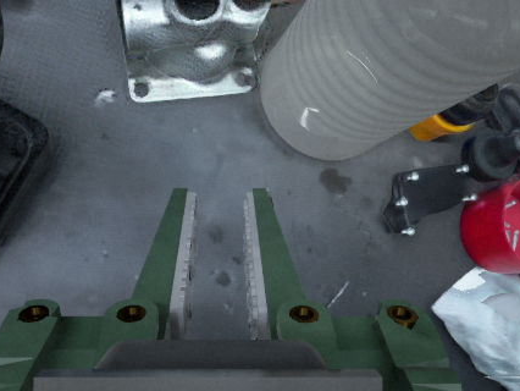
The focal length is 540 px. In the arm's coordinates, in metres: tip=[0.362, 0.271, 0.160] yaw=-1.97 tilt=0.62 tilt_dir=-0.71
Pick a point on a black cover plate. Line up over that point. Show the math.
Black cover plate: pixel (408, 186)
Spot straight below the gripper: (179, 246)
Error right in the picture ≈ 0.132 m
Error up in the picture ≈ 0.037 m
Picture right, in the arm's axes = (cos(yaw), sin(yaw)) = (cos(-1.97), sin(-1.97)) = (-0.389, -0.921)
Picture up, in the arm's axes = (-sin(yaw), cos(yaw)) = (0.921, -0.389)
Move = error right × picture right + error up × picture up = 0.132 × (-0.389, -0.921) + 0.037 × (0.921, -0.389) = (-0.017, -0.136) m
Target = tip + move = (0.362, 0.271) + (-0.017, -0.136) = (0.345, 0.135) m
Distance to move = √((-0.017)² + (-0.136)²) = 0.137 m
Lined up already (within 0.02 m)? 0.137 ≥ 0.02, so no
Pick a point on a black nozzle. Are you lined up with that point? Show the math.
Black nozzle: pixel (492, 159)
Spot straight below the gripper: (179, 246)
Error right in the picture ≈ 0.178 m
Error up in the picture ≈ 0.052 m
Picture right, in the arm's axes = (cos(yaw), sin(yaw)) = (cos(-1.97), sin(-1.97)) = (-0.389, -0.921)
Picture up, in the arm's axes = (-sin(yaw), cos(yaw)) = (0.921, -0.389)
Move = error right × picture right + error up × picture up = 0.178 × (-0.389, -0.921) + 0.052 × (0.921, -0.389) = (-0.021, -0.184) m
Target = tip + move = (0.362, 0.271) + (-0.021, -0.184) = (0.341, 0.087) m
Distance to move = √((-0.021)² + (-0.184)²) = 0.185 m
Lined up (within 0.02 m)? 0.185 ≥ 0.02, so no
